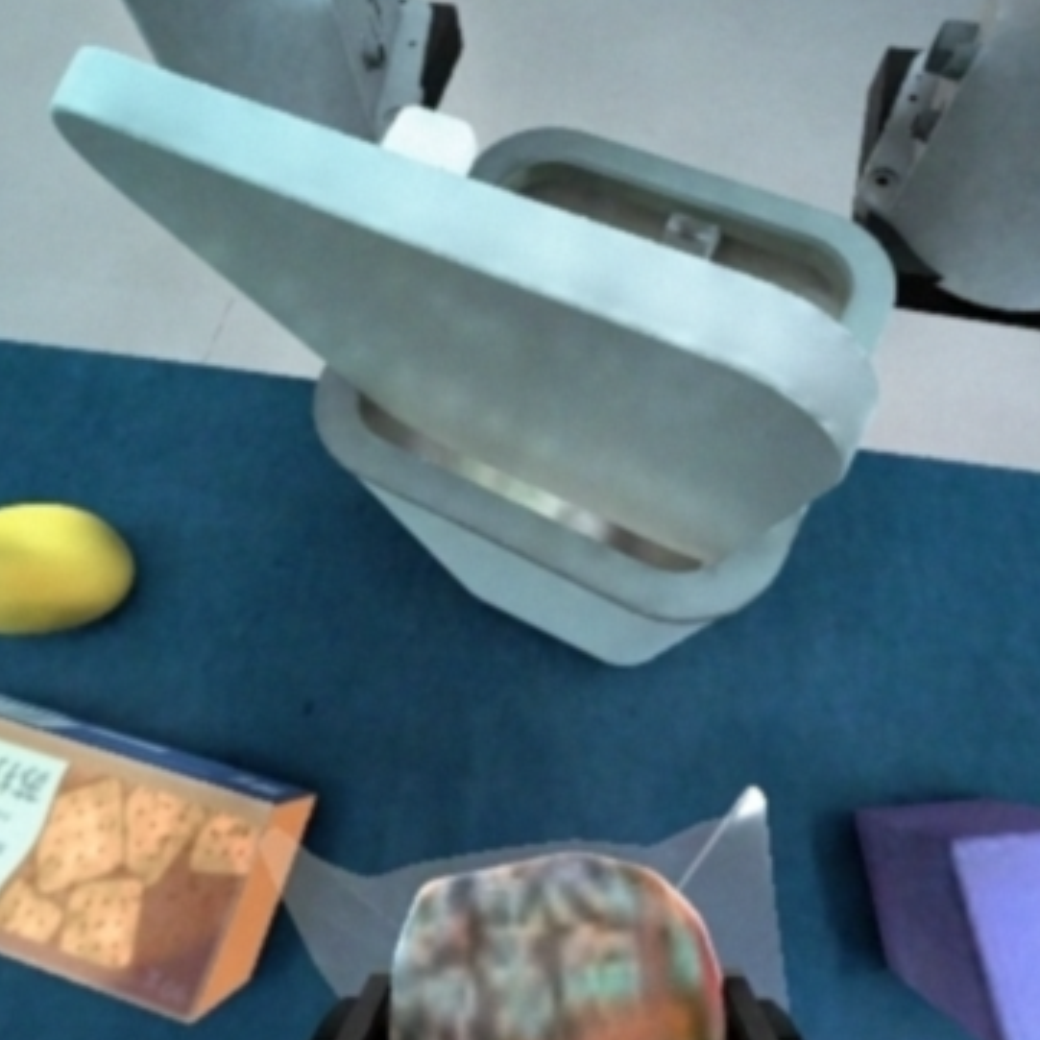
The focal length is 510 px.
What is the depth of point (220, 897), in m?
0.224
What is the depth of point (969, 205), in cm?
28.5
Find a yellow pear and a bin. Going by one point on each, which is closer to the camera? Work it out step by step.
Yellow pear: pixel (36, 568), depth ~ 25.2 cm
Bin: pixel (505, 318), depth ~ 5.7 cm
Comparison: 5.7 < 25.2
Answer: bin
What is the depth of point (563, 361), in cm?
6.1
